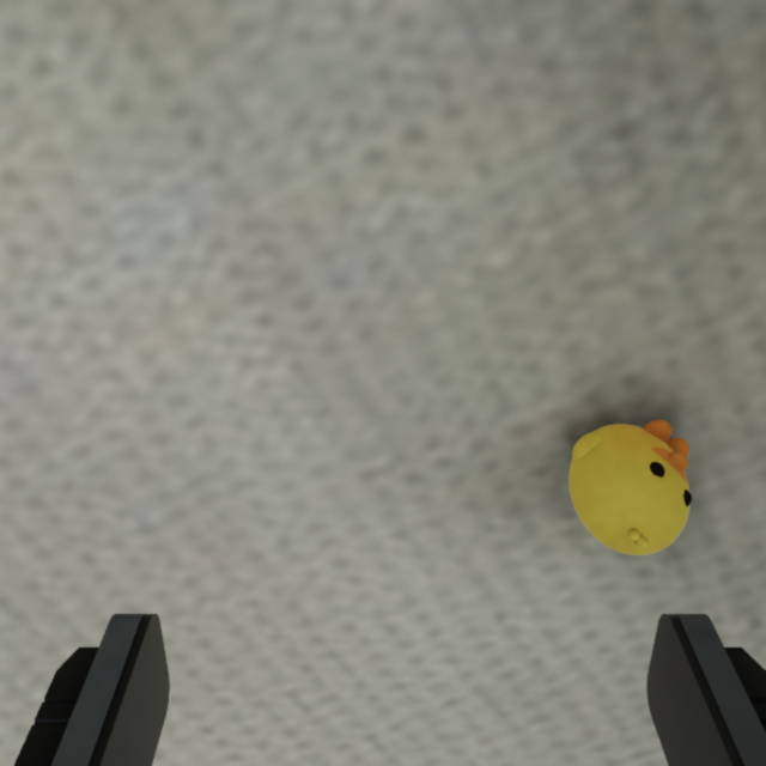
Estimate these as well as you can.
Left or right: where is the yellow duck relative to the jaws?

right

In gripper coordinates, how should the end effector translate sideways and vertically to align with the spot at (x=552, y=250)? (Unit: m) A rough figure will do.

right: 0.04, up: 0.04

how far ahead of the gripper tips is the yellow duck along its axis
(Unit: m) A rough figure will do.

0.06

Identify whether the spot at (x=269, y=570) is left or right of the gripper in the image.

left

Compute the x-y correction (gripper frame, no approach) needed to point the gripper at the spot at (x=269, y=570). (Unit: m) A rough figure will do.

left: 0.04, down: 0.07

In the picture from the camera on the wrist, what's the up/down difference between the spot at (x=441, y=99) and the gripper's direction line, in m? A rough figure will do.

up: 0.08

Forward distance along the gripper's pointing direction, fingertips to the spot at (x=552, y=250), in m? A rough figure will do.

0.09

